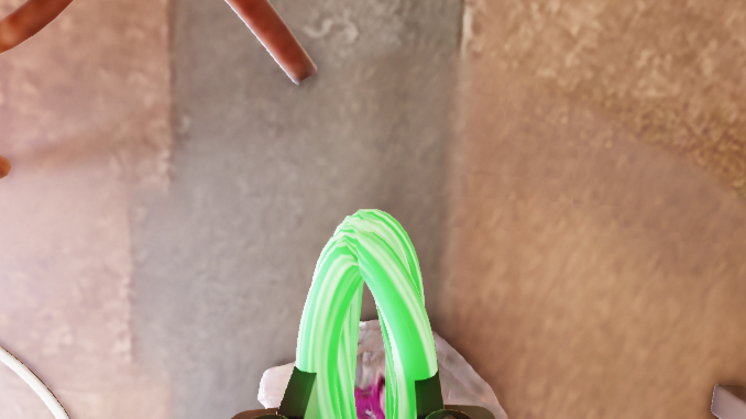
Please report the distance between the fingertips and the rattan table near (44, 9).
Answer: 26.7cm
